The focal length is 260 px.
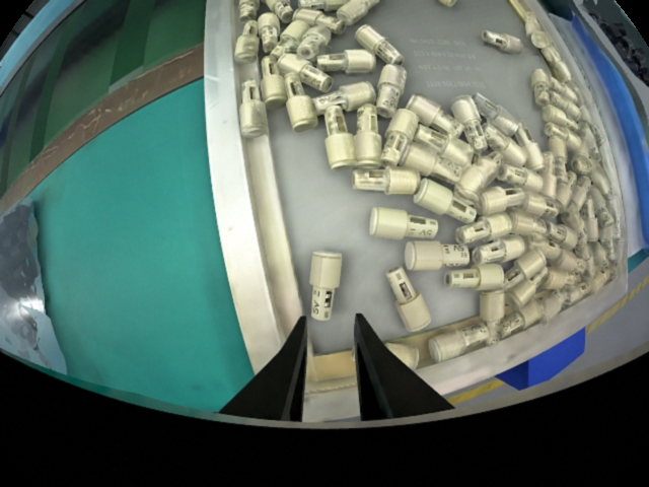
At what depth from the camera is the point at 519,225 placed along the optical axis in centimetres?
15.7

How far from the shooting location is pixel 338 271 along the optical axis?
16.6cm

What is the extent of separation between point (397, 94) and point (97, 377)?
424mm

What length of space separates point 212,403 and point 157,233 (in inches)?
6.28

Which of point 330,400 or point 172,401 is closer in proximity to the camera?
point 330,400

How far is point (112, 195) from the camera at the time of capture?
19.3cm

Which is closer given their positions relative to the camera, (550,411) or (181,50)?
(550,411)

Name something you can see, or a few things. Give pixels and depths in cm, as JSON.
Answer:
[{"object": "cream plastic component", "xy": [320, 265], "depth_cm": 16.3}]

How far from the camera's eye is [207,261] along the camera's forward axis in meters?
0.190

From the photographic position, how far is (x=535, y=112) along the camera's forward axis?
0.563ft

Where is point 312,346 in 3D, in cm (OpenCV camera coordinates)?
(-0.9, 7.6, 18.3)

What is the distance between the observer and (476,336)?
157 millimetres

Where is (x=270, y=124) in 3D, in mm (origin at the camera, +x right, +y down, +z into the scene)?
(-41, -90, 181)

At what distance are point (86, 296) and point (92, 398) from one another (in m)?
0.307

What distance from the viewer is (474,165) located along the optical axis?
6.32 inches

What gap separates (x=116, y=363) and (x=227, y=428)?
30.4 cm

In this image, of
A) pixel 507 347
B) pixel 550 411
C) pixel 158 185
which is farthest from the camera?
pixel 158 185

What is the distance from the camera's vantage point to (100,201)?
0.636ft
